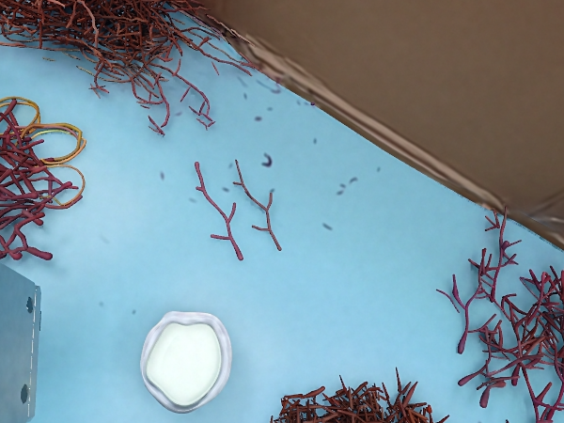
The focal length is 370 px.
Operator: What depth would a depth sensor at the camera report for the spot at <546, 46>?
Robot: Close to 25.2cm.
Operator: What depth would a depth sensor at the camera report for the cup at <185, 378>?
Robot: Close to 22.1cm.
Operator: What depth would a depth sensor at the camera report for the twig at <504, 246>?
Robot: Close to 34.1cm.
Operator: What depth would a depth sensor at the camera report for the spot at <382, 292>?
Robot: Close to 30.9cm.
